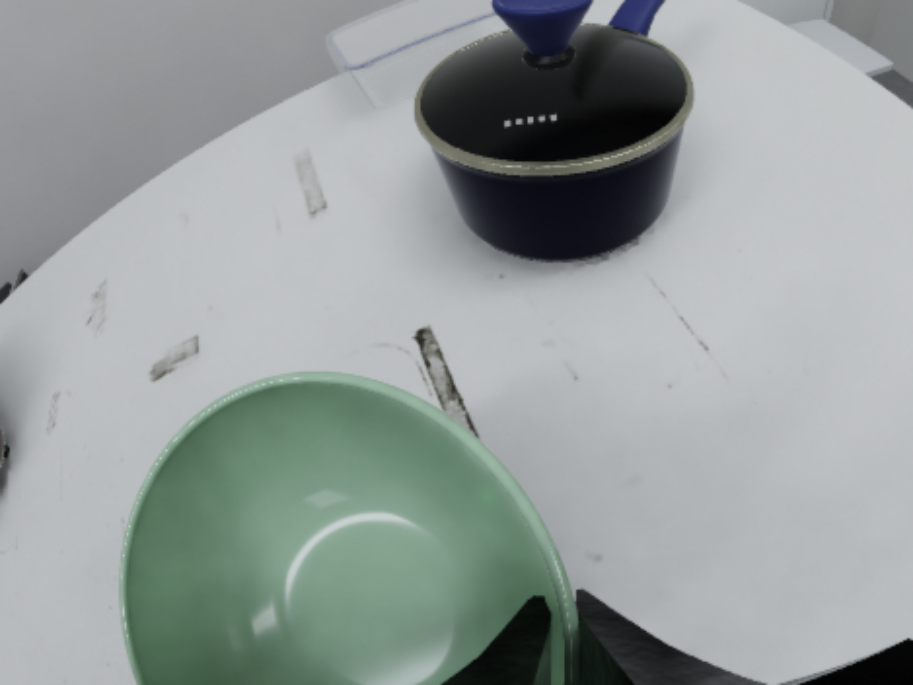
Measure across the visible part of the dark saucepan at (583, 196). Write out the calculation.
Real span ≈ 13.2 cm
Endpoints: (455, 208), (671, 188)
Apparent span = √((671 - 455)² + (208 - 188)²) = 217 px
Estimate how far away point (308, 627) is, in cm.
11.7
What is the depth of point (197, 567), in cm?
10.9
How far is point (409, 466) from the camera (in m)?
0.13
